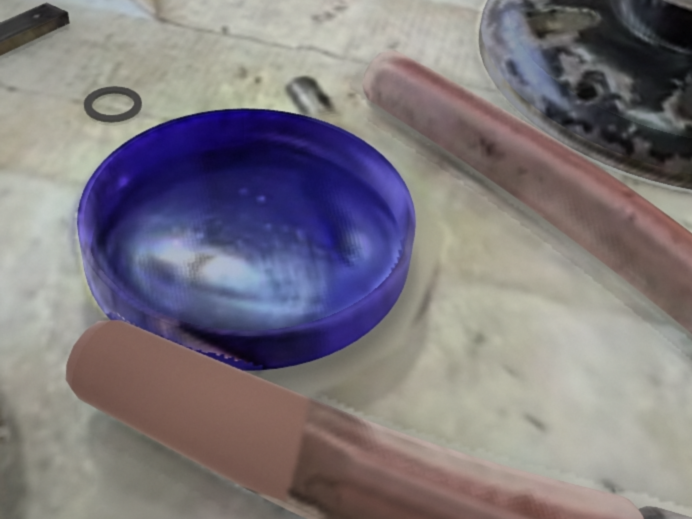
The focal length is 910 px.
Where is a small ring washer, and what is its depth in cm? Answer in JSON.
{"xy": [90, 110], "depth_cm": 24.0}
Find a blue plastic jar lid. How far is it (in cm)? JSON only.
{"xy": [258, 225], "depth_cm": 21.4}
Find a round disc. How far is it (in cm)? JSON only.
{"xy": [598, 45], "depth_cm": 26.1}
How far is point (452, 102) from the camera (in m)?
0.234
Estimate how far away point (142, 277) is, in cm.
19.9
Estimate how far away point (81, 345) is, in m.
0.167
